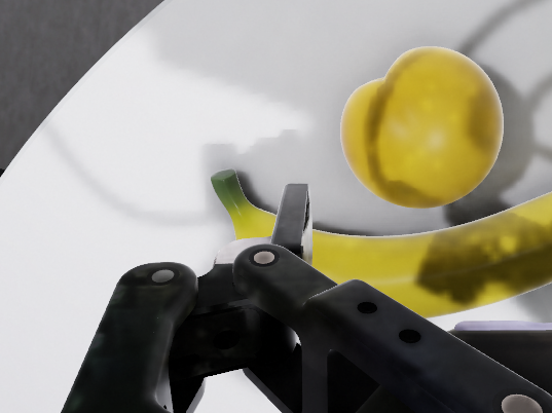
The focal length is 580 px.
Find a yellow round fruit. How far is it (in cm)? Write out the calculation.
Pixel: (418, 124)
Opposite edges: (359, 181), (491, 81)
Size in the image = √((491 - 359)² + (181 - 81)²) = 166 px
Physical size ≈ 5.9 cm
Distance from the camera = focal length · physical size / size in the image = 580 · 5.9 / 166 = 20.6 cm
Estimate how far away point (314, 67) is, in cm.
24.1
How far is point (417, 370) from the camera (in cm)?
7.7
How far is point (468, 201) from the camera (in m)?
0.261
